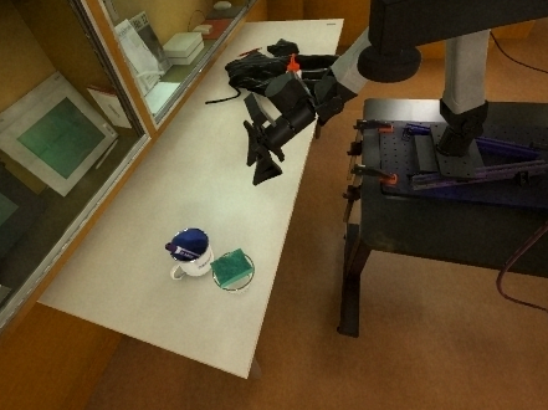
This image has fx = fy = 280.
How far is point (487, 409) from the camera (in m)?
1.064
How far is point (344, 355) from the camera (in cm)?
124.0
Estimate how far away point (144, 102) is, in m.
0.907
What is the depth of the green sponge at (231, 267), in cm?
60.8
